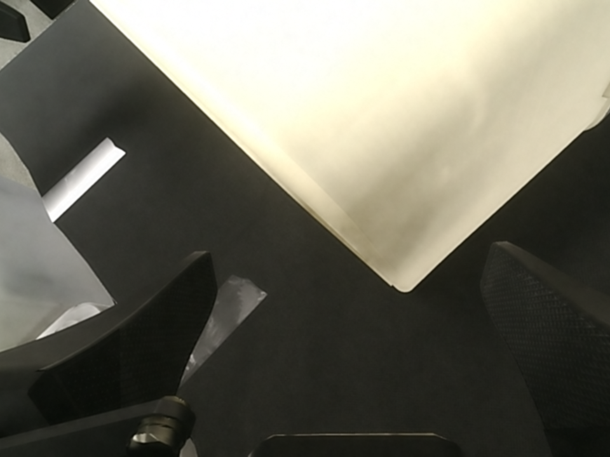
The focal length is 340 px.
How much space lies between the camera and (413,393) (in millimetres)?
247

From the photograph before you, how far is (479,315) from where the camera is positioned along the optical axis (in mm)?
249

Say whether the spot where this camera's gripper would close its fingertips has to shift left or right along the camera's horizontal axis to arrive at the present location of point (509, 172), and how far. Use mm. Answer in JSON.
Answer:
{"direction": "right", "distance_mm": 100}

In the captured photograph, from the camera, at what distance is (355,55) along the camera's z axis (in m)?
0.094

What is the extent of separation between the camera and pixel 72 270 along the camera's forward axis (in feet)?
3.661

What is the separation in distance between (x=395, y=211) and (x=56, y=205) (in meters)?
0.476

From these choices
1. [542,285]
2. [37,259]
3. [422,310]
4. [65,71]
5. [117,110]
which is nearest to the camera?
[542,285]

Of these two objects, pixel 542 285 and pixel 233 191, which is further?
pixel 233 191

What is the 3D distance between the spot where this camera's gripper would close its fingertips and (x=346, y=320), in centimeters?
17.0

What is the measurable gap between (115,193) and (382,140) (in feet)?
1.355

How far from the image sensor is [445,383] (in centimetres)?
24.2

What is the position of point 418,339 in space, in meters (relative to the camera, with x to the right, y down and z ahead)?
(0.089, 0.086, 0.259)

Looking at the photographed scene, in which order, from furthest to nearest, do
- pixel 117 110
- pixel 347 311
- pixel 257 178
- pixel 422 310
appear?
1. pixel 117 110
2. pixel 257 178
3. pixel 347 311
4. pixel 422 310

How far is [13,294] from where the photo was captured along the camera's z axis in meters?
0.869

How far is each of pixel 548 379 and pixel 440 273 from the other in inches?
7.50

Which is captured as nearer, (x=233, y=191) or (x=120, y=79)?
(x=233, y=191)

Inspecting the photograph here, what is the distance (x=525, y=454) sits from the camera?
0.697 feet

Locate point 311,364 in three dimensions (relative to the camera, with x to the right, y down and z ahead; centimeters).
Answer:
(0.7, 11.1, 28.0)

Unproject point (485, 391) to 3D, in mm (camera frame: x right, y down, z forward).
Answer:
(128, 115, 232)

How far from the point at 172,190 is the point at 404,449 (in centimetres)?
40.6

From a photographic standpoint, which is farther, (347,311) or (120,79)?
(120,79)

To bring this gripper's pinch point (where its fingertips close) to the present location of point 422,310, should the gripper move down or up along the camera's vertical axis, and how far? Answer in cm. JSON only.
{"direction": "down", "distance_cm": 5.2}

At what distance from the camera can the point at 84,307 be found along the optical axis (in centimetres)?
60.7

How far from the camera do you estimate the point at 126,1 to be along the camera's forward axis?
0.144m

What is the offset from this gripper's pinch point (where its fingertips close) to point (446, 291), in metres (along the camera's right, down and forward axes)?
(0.097, 0.037, 0.137)

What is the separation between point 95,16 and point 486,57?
701mm

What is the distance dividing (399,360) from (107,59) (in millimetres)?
578
